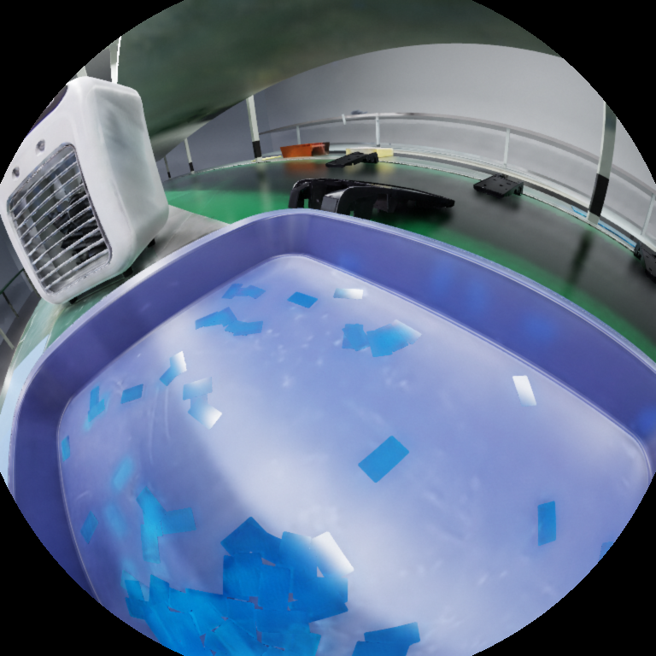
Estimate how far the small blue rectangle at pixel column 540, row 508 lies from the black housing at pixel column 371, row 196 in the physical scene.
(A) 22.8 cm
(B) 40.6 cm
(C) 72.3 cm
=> (A)
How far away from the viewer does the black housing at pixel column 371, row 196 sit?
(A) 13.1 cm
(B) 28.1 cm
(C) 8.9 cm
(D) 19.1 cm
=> (D)
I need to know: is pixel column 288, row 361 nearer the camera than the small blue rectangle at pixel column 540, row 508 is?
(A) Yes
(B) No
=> (B)
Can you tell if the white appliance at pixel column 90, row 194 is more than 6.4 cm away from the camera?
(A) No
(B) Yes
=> (B)
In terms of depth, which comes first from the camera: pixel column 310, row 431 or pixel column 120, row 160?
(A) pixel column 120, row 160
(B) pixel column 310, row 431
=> (B)
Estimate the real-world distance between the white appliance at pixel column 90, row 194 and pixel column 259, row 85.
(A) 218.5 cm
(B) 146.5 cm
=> (B)
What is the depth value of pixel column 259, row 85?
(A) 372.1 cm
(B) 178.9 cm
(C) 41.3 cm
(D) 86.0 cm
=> (D)
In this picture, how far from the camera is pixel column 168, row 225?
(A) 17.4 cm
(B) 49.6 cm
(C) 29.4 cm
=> (C)
